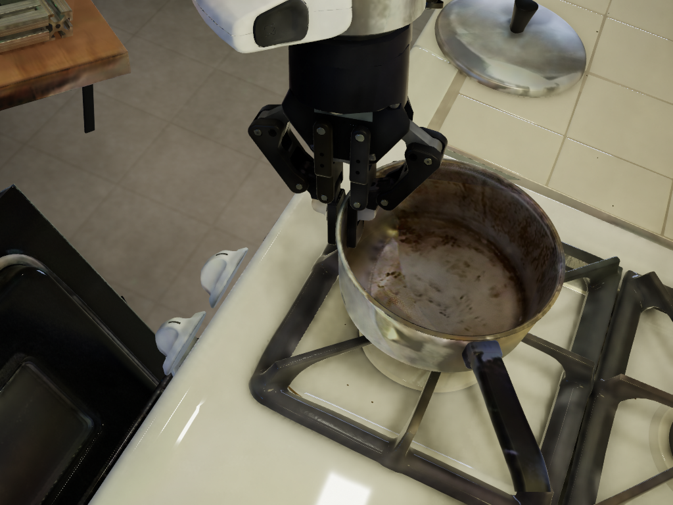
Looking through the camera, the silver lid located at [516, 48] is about 88.8 centimetres away.
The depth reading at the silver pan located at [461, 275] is 66.9 centimetres.
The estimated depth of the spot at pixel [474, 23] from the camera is 90.6 centimetres.
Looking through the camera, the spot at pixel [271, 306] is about 67.5 centimetres away.
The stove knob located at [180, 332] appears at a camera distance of 69.0 centimetres.
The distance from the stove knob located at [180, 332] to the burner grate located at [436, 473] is 22.5 centimetres.
